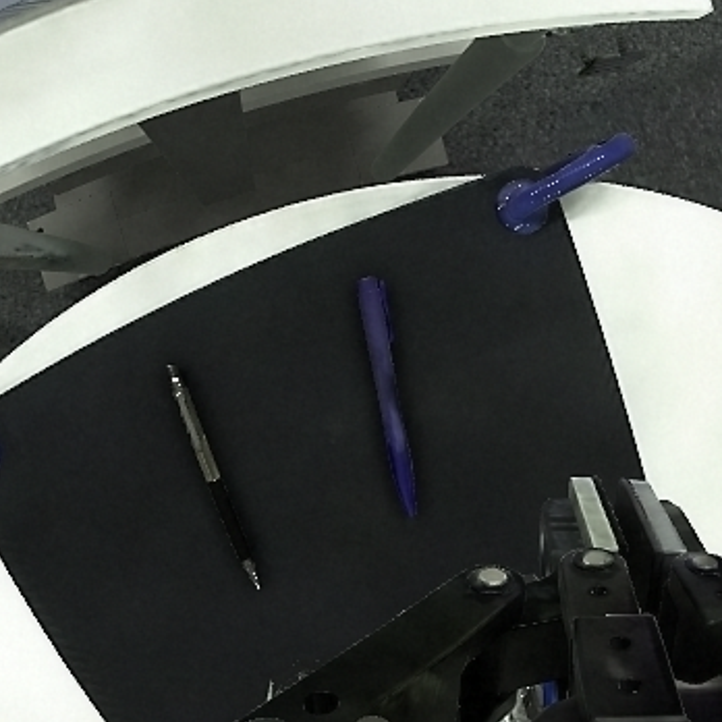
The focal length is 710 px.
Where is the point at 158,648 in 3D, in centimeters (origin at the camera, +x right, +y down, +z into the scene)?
(-12.3, 16.2, 38.5)

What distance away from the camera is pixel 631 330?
1.311ft

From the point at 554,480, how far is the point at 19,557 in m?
0.316

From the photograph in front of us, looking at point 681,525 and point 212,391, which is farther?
point 212,391

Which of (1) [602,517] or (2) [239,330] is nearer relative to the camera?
(1) [602,517]

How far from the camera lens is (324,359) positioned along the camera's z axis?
0.380m

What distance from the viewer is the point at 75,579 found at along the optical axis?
375 millimetres

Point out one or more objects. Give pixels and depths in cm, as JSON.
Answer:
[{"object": "purple pen", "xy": [376, 322], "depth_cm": 36.9}, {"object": "silver black pen", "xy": [214, 482], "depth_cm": 37.1}]

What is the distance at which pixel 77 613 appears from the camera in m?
0.377

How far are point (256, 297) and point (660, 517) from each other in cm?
27.5

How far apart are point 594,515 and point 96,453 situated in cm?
30.5

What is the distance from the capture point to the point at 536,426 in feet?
1.301

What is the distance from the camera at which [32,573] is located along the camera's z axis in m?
0.372

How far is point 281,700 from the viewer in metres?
0.084

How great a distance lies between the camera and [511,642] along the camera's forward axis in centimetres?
10.6

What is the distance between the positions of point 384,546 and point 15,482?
0.215 metres

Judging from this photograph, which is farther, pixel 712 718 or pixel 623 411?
pixel 623 411

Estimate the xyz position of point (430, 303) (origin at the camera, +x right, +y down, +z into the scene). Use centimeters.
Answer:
(3.7, -3.1, 38.3)
